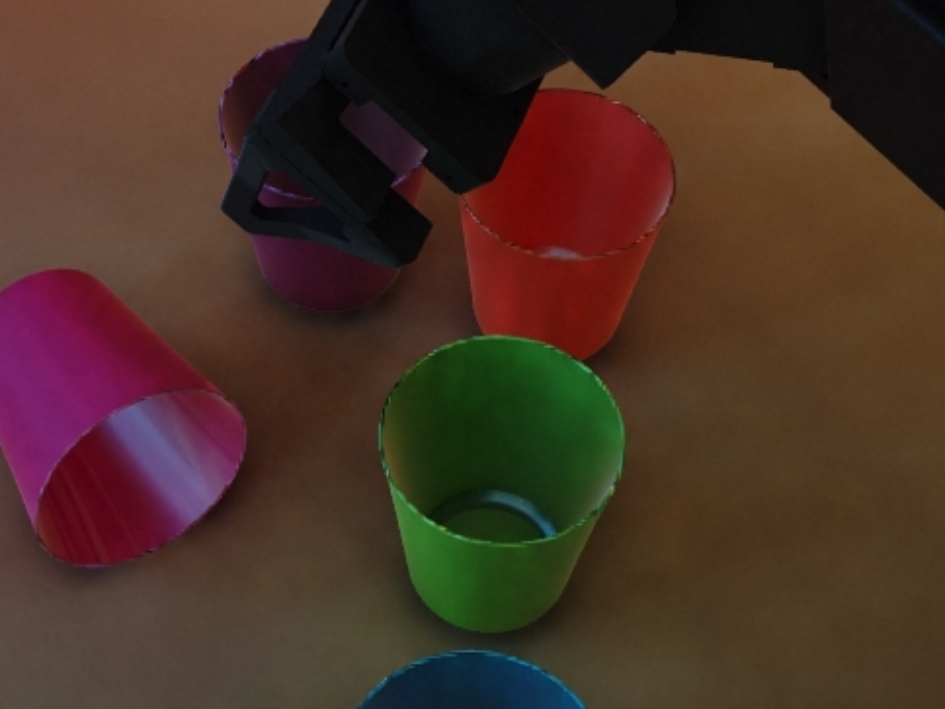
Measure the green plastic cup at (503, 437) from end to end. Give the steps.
Physical size: about 9.7 cm
Opposite edges: (421, 599), (551, 345)
Apparent size = sqrt((551 - 421)^2 + (599 - 345)^2) = 285 px
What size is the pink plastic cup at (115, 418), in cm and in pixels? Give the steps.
Physical size: about 10.3 cm
Opposite edges: (54, 269), (167, 543)
Apparent size = sqrt((167 - 54)^2 + (543 - 269)^2) = 296 px
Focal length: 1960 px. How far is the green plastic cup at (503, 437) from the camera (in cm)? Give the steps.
Distance from the camera = focal length * physical size / apparent size = 1960 * 9.7 / 285 = 66.7 cm
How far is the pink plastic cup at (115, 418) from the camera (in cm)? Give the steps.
Distance from the camera = focal length * physical size / apparent size = 1960 * 10.3 / 296 = 68.2 cm
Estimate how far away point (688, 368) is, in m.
0.744
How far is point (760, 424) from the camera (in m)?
0.731
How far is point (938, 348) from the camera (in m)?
0.757
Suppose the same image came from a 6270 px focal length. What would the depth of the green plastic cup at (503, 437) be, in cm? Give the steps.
Distance from the camera = focal length * physical size / apparent size = 6270 * 9.7 / 285 = 213.4 cm
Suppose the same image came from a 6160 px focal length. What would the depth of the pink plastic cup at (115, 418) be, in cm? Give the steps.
Distance from the camera = focal length * physical size / apparent size = 6160 * 10.3 / 296 = 214.4 cm
